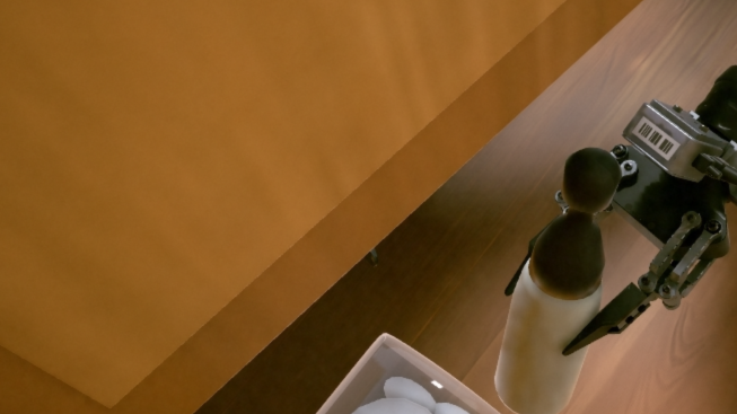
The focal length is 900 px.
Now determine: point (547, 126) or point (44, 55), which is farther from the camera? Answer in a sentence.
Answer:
I think point (547, 126).
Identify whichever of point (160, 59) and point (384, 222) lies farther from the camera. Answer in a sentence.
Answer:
My answer is point (384, 222).
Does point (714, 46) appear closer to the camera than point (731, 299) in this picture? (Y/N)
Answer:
N
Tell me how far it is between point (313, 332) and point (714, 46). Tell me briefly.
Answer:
Best guess: 58.0 cm.
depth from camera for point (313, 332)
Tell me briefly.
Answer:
Depth: 100.1 cm.
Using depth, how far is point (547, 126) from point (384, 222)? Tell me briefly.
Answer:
Estimated: 67.2 cm.
